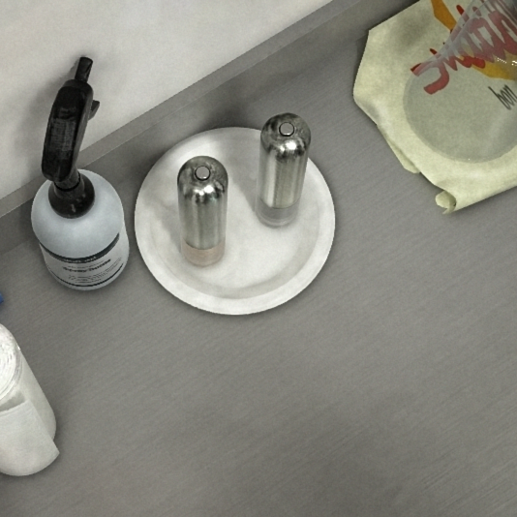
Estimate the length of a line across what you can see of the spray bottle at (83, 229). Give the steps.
True size ≈ 9.2 cm
Opposite edges: (39, 245), (123, 216)
Size in pixels = sqrt((123 - 39)^2 + (245 - 216)^2) = 89 px
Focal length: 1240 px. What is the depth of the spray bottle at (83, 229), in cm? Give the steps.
Depth = focal length * true size / size in pixels = 1240 * 9.2 / 89 = 128.2 cm
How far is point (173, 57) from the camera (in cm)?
127.8
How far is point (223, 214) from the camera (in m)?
1.262
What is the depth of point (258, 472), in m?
1.322
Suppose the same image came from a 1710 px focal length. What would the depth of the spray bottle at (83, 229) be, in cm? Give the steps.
Depth = focal length * true size / size in pixels = 1710 * 9.2 / 89 = 176.8 cm
